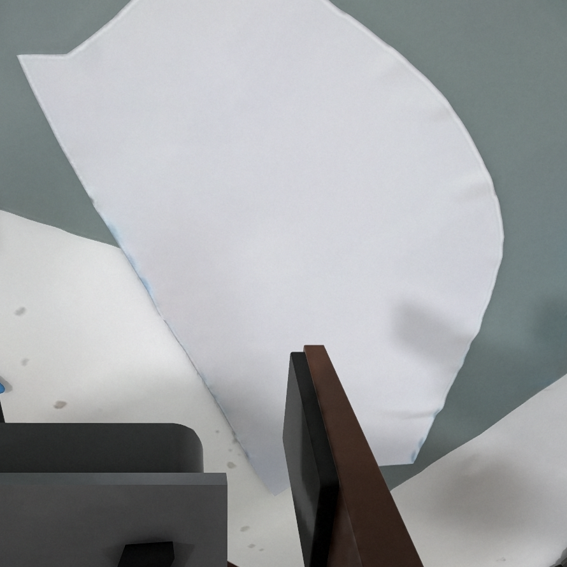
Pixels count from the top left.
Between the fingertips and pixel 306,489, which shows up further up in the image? In the image, the fingertips appear further up.
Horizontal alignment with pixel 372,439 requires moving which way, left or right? Right.
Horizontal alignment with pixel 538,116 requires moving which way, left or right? Right.
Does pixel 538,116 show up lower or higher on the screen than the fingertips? In the 2D image, pixel 538,116 appears higher than the fingertips.
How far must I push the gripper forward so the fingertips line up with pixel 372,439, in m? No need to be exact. 0.20 m from the fingertips.
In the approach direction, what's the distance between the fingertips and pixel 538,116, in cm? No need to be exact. 19 cm from the fingertips.
